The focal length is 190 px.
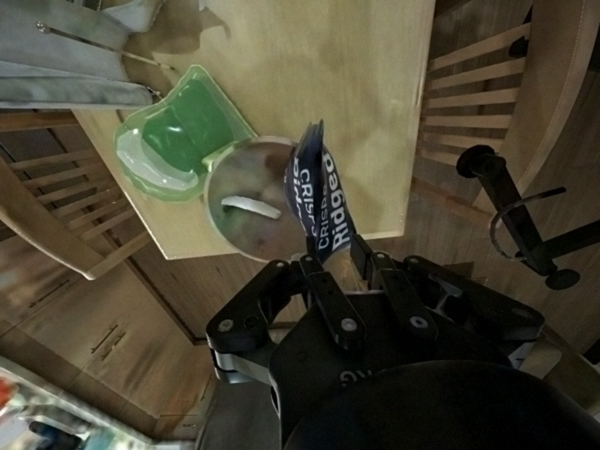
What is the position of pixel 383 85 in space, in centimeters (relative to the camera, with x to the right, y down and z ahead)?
(16.6, -27.7, 38.6)

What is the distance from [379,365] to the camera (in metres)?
0.064

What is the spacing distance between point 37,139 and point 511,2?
7.982ft

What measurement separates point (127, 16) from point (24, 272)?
1.502 m

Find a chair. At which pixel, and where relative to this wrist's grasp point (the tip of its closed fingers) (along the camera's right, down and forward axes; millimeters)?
[575,29], offset (347, -284, 93)

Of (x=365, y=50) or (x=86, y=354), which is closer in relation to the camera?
(x=365, y=50)

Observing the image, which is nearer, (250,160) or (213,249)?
(250,160)

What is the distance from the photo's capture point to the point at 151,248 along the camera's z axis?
1587 millimetres

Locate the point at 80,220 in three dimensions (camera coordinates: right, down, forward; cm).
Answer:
(-63.2, -1.2, 55.9)

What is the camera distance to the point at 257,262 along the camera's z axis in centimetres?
161.7

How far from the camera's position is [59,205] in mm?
1131

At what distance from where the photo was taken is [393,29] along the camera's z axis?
345 mm

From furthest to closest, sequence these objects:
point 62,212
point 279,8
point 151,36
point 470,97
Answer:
1. point 62,212
2. point 470,97
3. point 151,36
4. point 279,8

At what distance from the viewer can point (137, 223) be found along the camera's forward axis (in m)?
1.466

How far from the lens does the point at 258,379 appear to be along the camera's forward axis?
73 mm

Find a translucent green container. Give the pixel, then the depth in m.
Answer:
(176, 145), 0.324 m

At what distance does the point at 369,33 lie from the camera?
349mm

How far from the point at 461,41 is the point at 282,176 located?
3.801ft

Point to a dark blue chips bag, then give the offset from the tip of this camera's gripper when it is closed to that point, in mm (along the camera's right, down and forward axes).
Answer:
(314,205), offset (-12, -40, 45)

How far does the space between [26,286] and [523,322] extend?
1830 millimetres

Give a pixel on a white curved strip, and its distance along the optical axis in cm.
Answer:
(243,202), 46.8 cm

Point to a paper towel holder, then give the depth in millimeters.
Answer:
(48, 29), 191 millimeters
